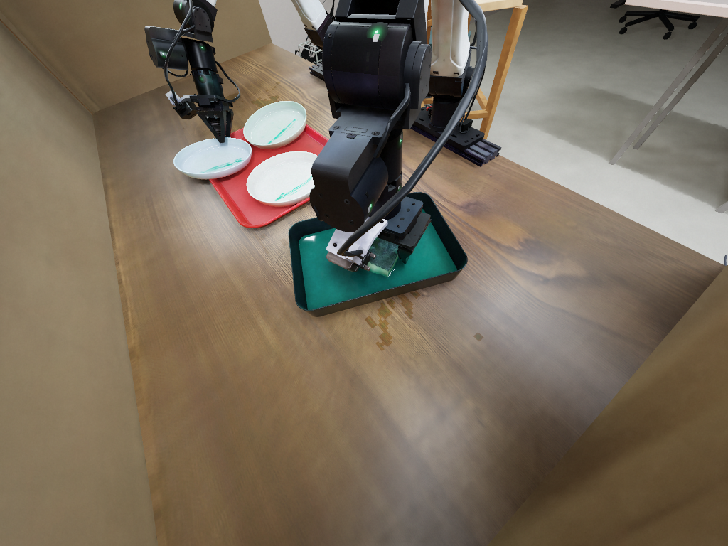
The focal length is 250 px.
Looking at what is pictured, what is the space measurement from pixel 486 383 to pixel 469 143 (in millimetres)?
494

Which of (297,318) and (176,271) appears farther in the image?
(176,271)

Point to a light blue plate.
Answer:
(217, 163)

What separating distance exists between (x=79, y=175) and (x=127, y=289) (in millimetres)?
376

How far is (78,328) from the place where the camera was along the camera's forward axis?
0.345 metres

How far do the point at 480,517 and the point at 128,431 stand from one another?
1.406ft

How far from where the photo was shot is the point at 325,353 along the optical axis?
1.196 feet

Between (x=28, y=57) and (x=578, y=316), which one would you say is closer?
(x=578, y=316)

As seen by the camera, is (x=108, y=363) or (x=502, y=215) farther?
(x=502, y=215)

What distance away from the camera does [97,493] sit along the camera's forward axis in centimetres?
25.1

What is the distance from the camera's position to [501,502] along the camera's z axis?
0.261 m

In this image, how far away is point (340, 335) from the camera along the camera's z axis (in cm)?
37.7

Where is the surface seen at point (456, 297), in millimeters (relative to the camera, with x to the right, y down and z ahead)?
(144, 38, 391)

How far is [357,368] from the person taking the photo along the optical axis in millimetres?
349

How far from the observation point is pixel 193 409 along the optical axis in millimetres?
342

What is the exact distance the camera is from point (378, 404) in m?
0.322

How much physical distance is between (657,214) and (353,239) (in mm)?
1964

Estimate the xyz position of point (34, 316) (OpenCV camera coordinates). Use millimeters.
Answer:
(-398, 53, 301)
